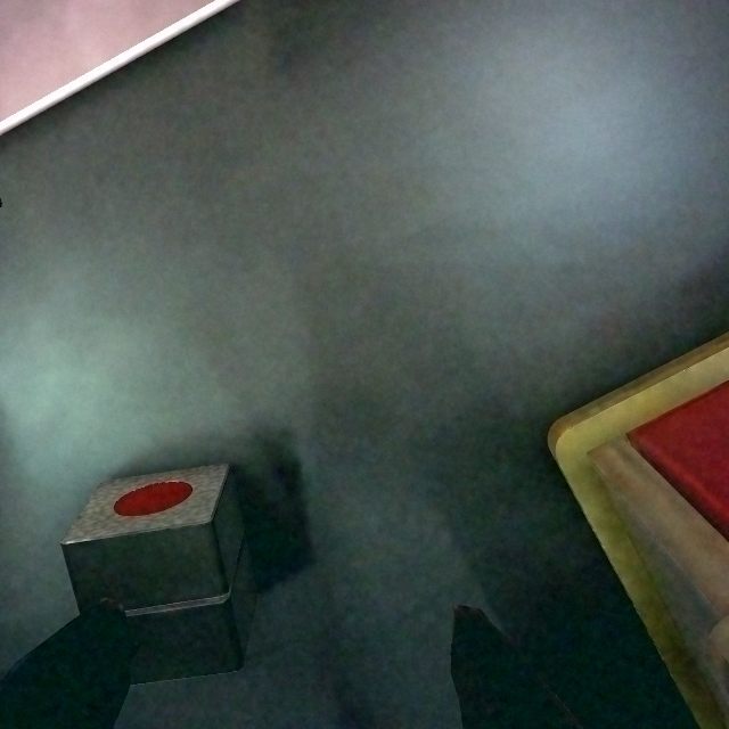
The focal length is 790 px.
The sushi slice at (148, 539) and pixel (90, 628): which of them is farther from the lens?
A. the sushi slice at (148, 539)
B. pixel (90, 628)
A.
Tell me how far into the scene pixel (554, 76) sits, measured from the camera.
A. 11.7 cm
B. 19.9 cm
B.
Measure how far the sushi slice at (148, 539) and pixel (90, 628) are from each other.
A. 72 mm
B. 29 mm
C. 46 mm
C.
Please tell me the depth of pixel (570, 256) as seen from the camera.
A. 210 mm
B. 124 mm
A.
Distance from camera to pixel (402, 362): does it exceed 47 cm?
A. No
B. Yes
A.
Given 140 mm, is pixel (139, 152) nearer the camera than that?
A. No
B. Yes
A.
